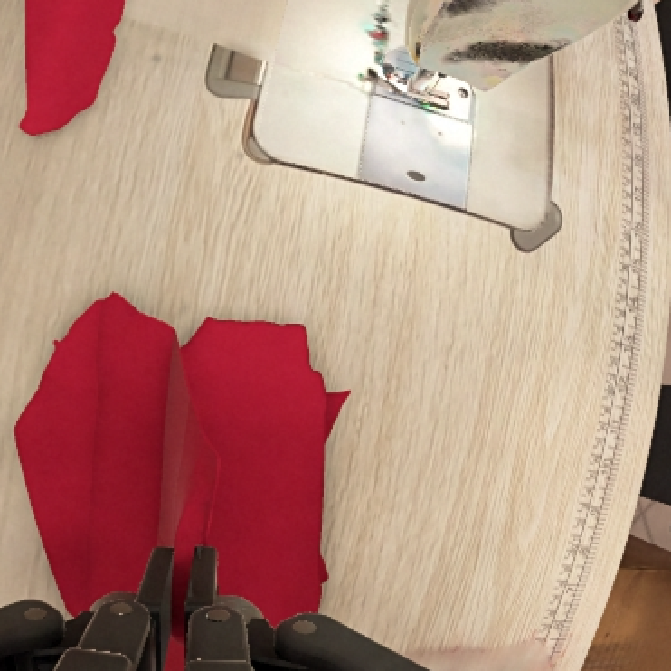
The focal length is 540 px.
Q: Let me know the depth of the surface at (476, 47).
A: 20.9 centimeters
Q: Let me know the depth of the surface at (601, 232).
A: 31.8 centimeters
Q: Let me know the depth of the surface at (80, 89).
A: 25.6 centimeters
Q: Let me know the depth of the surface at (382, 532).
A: 27.9 centimeters
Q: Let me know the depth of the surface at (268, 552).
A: 25.9 centimeters
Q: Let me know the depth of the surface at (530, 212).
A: 30.7 centimeters
